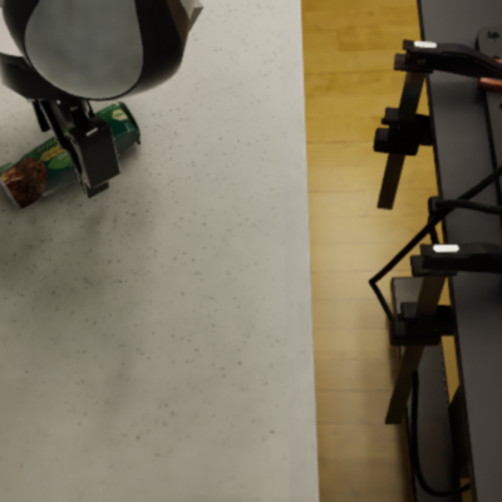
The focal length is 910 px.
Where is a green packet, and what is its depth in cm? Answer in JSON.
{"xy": [39, 177], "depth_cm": 77.1}
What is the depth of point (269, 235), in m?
0.738
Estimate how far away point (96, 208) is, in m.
0.773
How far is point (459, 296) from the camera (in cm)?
69.8
